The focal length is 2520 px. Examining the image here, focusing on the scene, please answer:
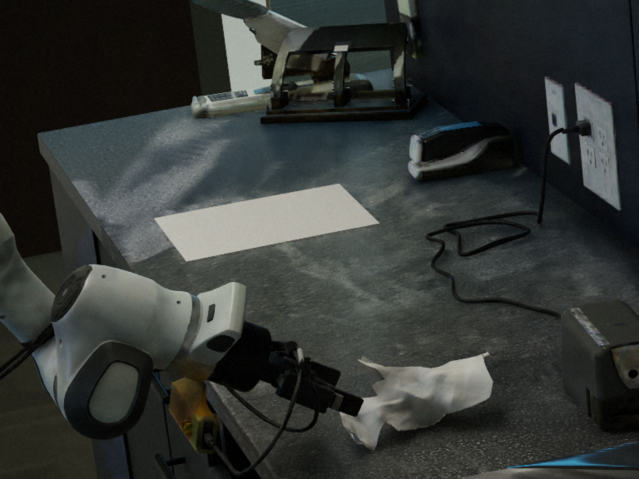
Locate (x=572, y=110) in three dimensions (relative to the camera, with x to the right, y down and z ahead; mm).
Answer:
(353, -180, 3506)

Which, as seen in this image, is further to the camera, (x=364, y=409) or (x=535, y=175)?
(x=535, y=175)

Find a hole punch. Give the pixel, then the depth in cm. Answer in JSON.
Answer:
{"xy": [321, 43], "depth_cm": 416.0}

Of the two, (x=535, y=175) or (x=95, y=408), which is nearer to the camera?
(x=95, y=408)

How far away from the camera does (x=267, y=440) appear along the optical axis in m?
2.880

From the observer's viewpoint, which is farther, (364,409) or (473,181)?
(473,181)

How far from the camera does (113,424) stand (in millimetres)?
2680

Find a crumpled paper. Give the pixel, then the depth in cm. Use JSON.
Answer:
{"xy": [407, 390], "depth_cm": 283.3}

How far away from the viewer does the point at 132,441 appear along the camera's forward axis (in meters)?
3.960

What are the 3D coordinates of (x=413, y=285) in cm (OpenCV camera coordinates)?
(12.3, 6.1, 332.1)

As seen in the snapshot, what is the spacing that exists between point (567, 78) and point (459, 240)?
0.916ft

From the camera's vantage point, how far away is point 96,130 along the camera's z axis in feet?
13.896

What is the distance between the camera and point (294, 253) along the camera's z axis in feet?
11.497

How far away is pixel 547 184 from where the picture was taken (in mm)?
3670

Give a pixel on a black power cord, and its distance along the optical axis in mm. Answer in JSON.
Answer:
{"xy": [538, 214], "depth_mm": 3469}

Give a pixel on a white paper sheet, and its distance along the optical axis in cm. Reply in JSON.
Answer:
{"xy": [276, 213], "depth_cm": 367.9}

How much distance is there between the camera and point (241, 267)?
3473 millimetres

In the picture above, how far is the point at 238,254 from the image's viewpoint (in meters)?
3.529

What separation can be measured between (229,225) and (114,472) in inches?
28.50

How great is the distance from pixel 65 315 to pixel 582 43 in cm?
104.2

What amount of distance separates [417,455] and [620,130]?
728 millimetres
